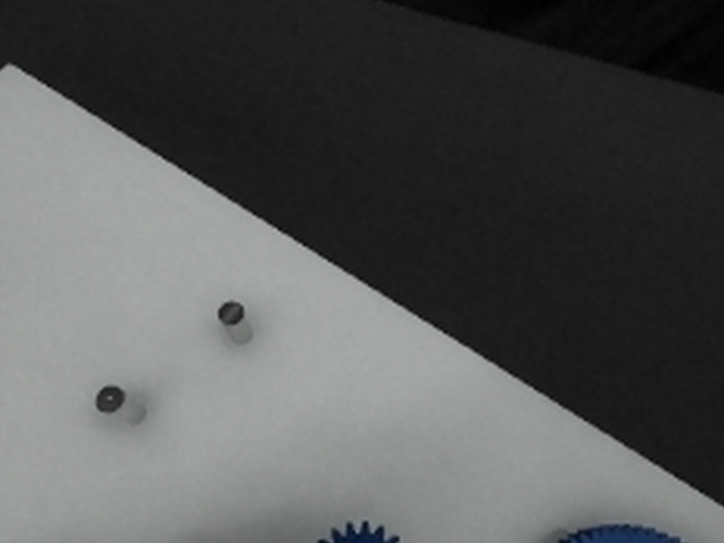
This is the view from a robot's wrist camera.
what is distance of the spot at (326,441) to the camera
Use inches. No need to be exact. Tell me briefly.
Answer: Depth: 6 inches.
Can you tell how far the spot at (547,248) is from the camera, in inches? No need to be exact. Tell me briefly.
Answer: The spot at (547,248) sits about 8 inches away.
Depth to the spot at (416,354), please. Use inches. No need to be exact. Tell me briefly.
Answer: Close to 7 inches.
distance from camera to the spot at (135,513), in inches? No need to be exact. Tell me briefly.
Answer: That's 6 inches.
